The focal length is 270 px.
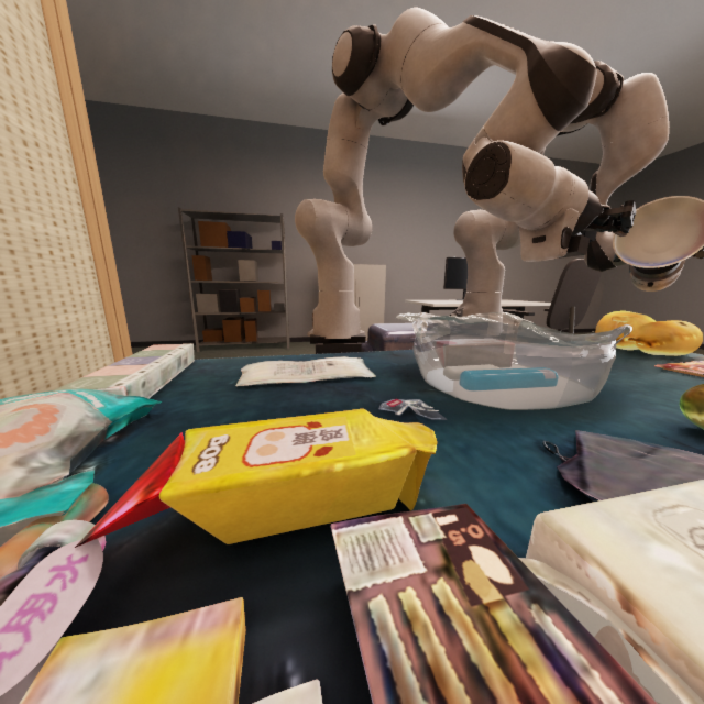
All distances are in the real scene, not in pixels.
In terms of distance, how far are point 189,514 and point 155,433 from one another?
221 mm

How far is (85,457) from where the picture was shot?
26.9 cm

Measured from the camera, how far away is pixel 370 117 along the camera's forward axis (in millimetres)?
671

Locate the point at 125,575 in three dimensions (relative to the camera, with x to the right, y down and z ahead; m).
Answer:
(-0.136, 0.134, 0.163)

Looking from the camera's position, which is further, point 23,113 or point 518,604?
point 23,113

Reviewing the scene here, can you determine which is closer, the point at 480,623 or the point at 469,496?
the point at 480,623

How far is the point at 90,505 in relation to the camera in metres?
0.19

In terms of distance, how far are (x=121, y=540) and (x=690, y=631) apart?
0.953 feet

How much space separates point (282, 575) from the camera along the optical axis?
164 millimetres

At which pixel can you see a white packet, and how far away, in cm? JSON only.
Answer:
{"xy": [260, 371], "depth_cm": 50.2}

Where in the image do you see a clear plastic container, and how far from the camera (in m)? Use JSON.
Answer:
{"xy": [534, 355], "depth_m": 0.356}

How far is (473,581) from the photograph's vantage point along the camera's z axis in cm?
11.9

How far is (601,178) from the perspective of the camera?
691 millimetres

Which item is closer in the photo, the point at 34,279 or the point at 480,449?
the point at 480,449

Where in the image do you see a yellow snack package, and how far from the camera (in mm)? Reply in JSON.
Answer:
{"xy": [336, 483], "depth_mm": 166}

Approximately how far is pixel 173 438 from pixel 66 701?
0.775 ft

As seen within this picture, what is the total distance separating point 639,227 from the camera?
53.0 centimetres

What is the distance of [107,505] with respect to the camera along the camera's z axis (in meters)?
0.21

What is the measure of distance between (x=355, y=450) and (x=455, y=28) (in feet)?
2.18

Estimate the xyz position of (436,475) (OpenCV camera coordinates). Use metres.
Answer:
(0.078, 0.115, 0.252)
